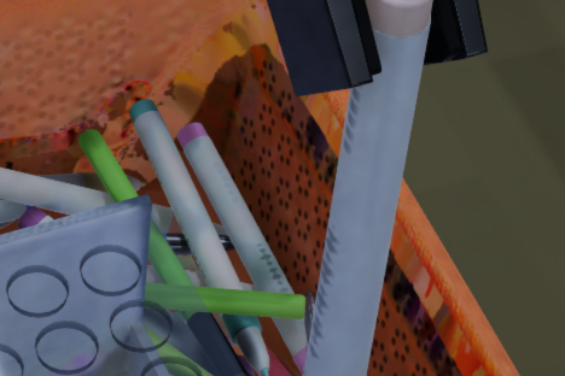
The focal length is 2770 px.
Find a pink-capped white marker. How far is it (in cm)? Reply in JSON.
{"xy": [400, 48], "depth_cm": 42.2}
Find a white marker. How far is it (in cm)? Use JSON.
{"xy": [178, 189], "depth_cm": 97.2}
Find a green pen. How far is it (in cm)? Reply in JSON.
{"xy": [250, 304], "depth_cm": 93.6}
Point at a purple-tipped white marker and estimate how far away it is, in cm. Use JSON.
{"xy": [264, 277], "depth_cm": 95.8}
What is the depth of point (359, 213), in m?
0.450
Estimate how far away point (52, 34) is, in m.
0.968
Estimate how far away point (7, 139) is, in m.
0.987
